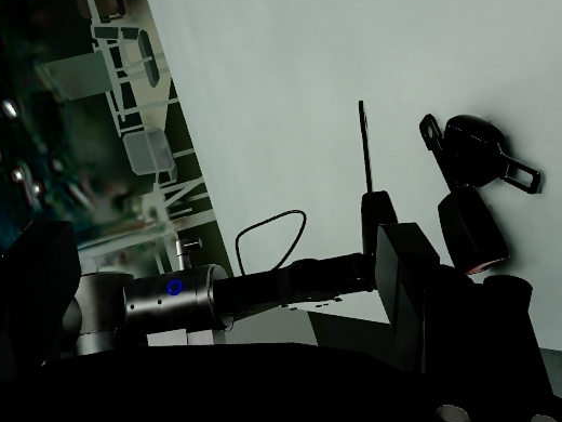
Input: Need depth of point 540,301 from the camera.
(A) 0.491m
(B) 0.937m
Output: A
Input: How far away from the viewer does the black seat belt buckle at 380,205 sit?
(A) 0.735m
(B) 0.447m
Output: B
Input: Relative to the camera, is point 152,386 farther off than point 463,212?
(A) Yes
(B) No
Output: B
Input: What distance separates point 458,69 from the camera?
(A) 0.504m
(B) 0.277m
Output: A
